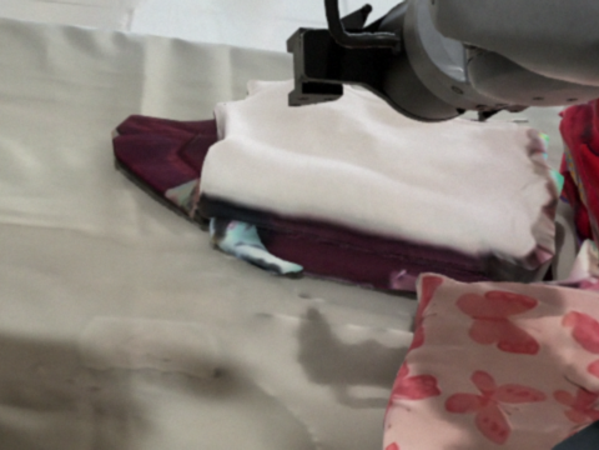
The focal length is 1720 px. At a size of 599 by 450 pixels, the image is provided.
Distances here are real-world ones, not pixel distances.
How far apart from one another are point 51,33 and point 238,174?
0.389 meters

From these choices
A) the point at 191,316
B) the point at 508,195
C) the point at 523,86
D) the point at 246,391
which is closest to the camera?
the point at 523,86

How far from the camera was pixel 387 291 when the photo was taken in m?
1.157

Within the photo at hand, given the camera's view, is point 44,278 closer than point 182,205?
Yes

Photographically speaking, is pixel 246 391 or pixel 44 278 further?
pixel 44 278

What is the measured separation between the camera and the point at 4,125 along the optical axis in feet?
4.314

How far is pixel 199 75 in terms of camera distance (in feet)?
4.746

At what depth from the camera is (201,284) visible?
1136 millimetres

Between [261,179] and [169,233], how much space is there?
78 millimetres

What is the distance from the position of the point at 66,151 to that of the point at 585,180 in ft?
1.269

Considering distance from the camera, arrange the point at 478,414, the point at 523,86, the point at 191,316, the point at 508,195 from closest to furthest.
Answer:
the point at 523,86
the point at 478,414
the point at 191,316
the point at 508,195

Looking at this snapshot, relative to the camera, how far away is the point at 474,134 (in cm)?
126.8

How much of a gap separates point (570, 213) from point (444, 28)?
571mm

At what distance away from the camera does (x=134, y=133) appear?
1.292 metres

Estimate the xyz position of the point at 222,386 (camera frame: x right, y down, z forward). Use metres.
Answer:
(-0.046, 0.097, 1.030)

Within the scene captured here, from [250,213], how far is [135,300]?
11.7cm

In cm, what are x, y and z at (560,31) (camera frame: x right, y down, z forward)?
(9.9, -7.3, 65.6)

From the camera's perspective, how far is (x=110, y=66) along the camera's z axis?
4.726 feet

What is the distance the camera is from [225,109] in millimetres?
1254

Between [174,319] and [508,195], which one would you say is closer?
[174,319]

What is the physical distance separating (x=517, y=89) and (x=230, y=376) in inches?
13.94

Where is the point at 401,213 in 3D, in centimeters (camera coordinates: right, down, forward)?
(6.8, -0.8, 115.4)

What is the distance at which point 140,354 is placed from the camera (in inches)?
41.37
